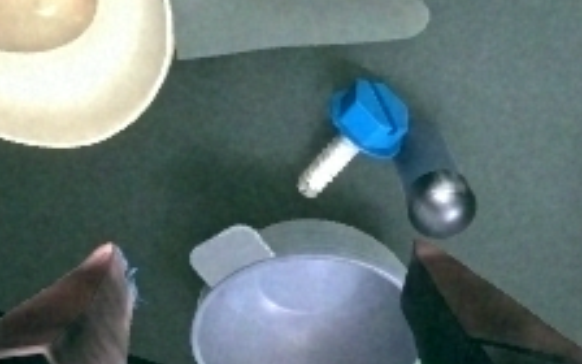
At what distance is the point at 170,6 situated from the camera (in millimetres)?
197

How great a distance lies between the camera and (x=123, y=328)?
0.304 ft

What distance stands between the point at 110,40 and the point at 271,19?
8.1 centimetres

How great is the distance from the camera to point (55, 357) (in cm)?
7.2

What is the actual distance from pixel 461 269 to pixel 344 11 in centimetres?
13.2

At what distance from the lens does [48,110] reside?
24.3 cm

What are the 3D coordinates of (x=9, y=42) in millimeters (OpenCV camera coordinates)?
(-105, -52, 195)

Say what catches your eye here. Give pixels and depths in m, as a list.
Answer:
- blue grey pot [346, 349]: 0.314 m
- blue toy screw [357, 115]: 0.218 m

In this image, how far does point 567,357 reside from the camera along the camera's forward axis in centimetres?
6.5

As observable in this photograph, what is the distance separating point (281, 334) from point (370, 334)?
0.054m

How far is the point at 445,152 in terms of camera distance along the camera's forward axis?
0.744ft

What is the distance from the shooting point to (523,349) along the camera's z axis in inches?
2.62

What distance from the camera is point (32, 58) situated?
0.773 feet

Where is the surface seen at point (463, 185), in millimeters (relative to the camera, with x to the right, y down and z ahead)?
(68, 2, 203)
